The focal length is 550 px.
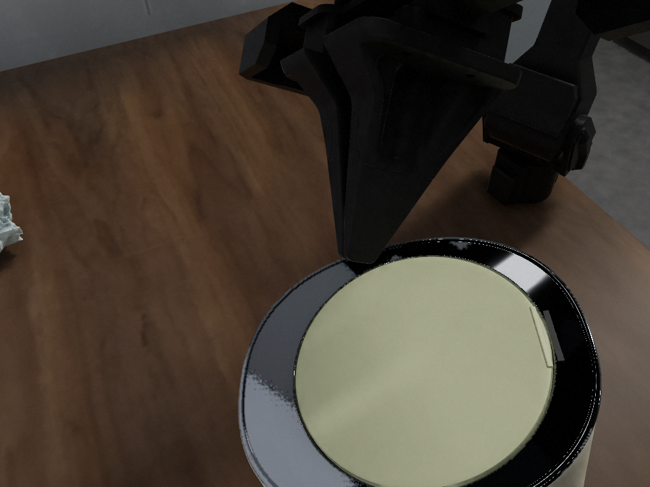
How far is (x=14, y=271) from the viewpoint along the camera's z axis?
0.51 metres

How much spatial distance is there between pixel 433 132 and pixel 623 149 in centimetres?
180.4

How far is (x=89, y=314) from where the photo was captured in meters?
0.47

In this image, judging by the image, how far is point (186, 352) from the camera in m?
0.45

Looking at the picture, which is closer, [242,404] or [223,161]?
[242,404]

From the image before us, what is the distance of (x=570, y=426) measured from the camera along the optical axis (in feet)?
0.58

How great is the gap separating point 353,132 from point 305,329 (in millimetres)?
93

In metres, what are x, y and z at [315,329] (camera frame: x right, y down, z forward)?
(-0.004, 0.036, 0.234)

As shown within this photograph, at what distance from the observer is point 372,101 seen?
0.17 meters

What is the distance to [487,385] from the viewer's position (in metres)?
0.19

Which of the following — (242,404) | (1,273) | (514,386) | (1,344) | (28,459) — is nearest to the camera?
(514,386)

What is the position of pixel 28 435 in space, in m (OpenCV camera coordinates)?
(-0.218, 0.141, 0.404)

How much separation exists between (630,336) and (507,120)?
20.2 centimetres

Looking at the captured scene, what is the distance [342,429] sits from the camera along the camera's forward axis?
20.1 centimetres

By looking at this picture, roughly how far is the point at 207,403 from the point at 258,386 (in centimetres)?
20.9

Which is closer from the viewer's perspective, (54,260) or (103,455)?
(103,455)

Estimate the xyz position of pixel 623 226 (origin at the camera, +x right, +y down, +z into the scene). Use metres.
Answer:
(0.817, -0.047, 1.517)

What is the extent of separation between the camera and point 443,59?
162mm

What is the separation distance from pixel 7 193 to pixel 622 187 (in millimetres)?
1591

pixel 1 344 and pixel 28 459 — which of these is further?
pixel 1 344

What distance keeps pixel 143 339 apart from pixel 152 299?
1.63 inches

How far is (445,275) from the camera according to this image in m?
0.23

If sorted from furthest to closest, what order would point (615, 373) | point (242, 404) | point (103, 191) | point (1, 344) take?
point (103, 191) → point (1, 344) → point (615, 373) → point (242, 404)
